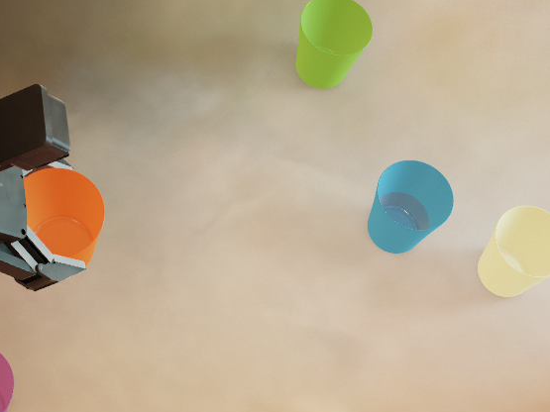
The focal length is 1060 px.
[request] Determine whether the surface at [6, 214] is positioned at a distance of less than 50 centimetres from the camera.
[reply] no
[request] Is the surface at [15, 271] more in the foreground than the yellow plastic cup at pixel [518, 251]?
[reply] yes
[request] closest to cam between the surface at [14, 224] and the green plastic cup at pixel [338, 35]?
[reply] the surface at [14, 224]
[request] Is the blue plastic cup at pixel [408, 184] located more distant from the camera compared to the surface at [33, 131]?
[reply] yes
